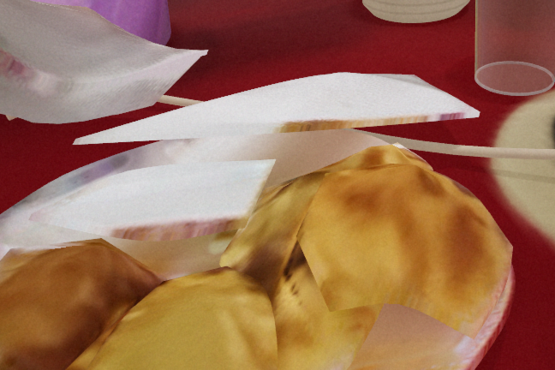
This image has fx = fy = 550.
**Question:** depth from camera for the fritter near <425, 270>
(Unit: inches) Digits only.
**Answer:** 7.6

**Question:** length the fritter near <425, 270> please
(Unit: inches) Digits only.
**Answer:** 3.0

